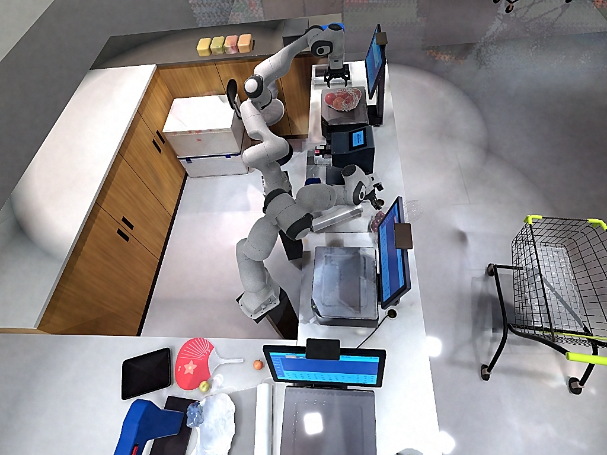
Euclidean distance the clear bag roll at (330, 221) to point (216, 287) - 1.3 m.
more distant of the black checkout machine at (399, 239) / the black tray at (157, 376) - The black tray.
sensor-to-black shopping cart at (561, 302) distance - 1.8 m.
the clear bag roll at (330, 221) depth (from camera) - 1.9 m.
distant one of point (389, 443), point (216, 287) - Point (216, 287).
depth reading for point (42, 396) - 1.6 m.
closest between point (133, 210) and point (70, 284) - Point (70, 284).
